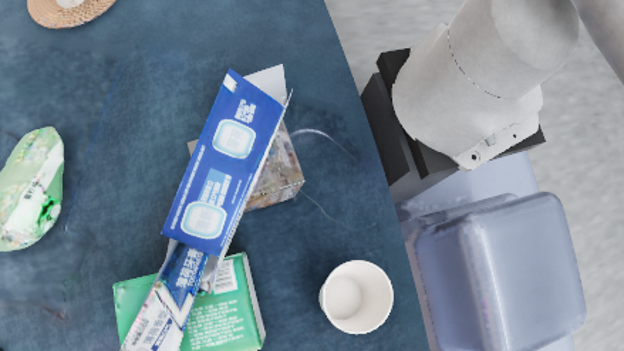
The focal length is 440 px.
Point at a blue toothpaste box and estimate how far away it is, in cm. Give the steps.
Location: (216, 179)
Endpoints: (192, 157), (255, 183)
Size in the image = sqrt((255 - 192)^2 + (183 - 157)^2) = 68 px
Actual size: about 6.5 cm
Depth = focal length * actual size / size in the image = 440 * 6.5 / 68 = 42.1 cm
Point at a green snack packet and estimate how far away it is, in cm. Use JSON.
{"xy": [30, 209], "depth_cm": 46.7}
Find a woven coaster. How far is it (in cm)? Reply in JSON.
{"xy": [41, 6], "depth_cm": 55.6}
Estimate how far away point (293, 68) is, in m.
0.549
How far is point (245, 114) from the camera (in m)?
0.417
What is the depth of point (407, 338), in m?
0.495
